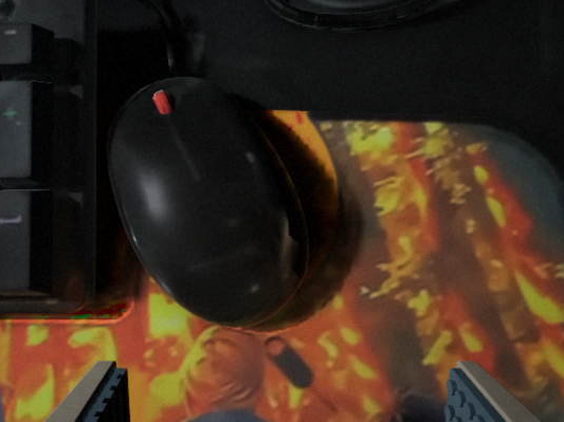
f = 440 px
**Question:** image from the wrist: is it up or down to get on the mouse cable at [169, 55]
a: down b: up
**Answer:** b

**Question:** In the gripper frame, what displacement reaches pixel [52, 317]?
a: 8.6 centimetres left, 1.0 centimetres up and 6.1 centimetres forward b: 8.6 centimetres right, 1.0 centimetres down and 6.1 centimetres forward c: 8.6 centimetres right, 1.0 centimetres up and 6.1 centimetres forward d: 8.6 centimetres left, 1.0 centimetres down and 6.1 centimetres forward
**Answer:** d

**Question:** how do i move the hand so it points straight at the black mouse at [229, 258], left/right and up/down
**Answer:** 1.6 centimetres left and 1.9 centimetres up

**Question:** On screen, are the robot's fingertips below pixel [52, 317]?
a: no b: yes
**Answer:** b

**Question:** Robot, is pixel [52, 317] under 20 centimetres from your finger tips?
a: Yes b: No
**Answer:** a

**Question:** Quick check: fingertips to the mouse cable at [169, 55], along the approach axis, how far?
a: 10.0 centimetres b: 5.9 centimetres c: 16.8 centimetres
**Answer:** a

